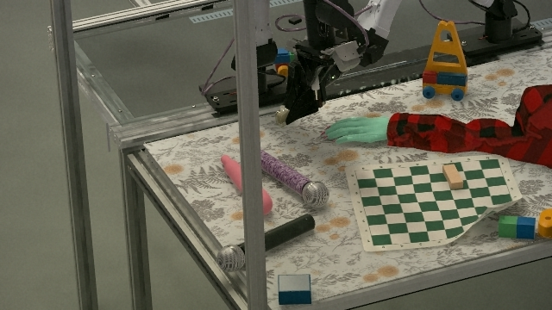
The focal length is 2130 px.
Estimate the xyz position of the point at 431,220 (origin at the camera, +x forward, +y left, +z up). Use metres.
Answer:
(4.253, -0.310, -0.132)

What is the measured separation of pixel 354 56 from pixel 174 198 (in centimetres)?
49.3

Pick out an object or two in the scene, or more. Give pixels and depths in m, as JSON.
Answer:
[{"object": "small nail polish bottle", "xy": [279, 115], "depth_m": 4.495}, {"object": "colourful toy block vehicle", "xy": [441, 80], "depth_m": 4.686}, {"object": "purple glitter microphone", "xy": [316, 192], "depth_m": 4.286}, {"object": "black microphone", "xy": [304, 226], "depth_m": 4.211}]

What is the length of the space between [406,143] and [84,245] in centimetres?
90.6

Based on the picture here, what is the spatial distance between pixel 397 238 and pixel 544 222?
290 mm

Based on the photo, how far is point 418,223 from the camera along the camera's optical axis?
4.244m

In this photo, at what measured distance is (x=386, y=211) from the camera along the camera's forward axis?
428.8 centimetres

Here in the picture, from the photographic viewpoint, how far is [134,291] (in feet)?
15.743

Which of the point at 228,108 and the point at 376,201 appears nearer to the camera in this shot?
the point at 376,201

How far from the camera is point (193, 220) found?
4.348m

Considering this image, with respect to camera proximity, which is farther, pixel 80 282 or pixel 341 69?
pixel 80 282

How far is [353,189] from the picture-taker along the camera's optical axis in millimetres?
4374

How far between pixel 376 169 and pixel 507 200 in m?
0.298

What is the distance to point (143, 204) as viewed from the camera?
4.701 metres

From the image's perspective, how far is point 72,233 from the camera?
498.8cm

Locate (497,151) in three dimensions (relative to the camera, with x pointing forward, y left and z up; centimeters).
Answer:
(446.8, -46.3, 0.6)

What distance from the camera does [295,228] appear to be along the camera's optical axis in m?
4.199

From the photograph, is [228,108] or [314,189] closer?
[314,189]
